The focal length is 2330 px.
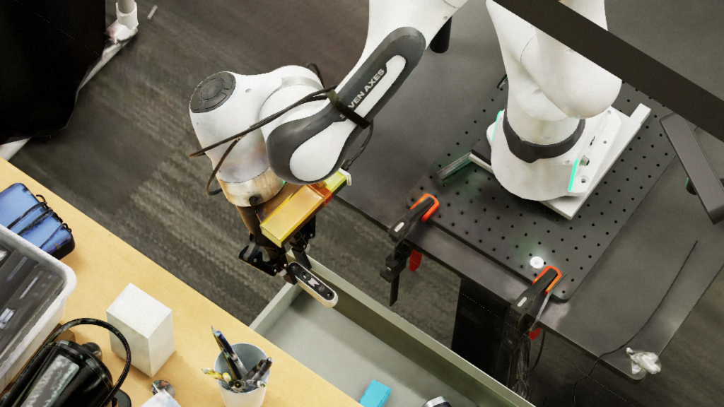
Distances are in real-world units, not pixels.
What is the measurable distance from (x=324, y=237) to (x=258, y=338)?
46.99 inches

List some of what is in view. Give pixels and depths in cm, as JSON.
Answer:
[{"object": "pen", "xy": [223, 340], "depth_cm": 313.4}, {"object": "white box", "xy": [148, 352], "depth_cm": 318.1}]

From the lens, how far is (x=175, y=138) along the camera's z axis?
14.999ft

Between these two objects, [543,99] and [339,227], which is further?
[339,227]

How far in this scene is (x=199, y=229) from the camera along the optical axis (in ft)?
14.667

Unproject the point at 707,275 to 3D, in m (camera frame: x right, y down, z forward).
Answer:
(0.534, 0.111, 3.599)

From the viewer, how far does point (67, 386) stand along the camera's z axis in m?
2.994

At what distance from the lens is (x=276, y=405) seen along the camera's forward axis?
323.4cm

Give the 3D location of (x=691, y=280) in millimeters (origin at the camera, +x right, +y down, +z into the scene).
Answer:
(508, 119, 3593)

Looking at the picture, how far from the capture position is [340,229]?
448.0cm

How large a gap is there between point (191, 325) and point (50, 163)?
4.325ft

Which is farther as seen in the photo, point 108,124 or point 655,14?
point 108,124

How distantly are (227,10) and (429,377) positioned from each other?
55.64 inches

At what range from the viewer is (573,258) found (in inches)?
141.36

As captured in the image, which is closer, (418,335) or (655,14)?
(418,335)

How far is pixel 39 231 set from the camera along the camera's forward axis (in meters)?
3.307

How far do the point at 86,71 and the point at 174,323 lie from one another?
1.385m

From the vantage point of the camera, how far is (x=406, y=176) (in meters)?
3.672
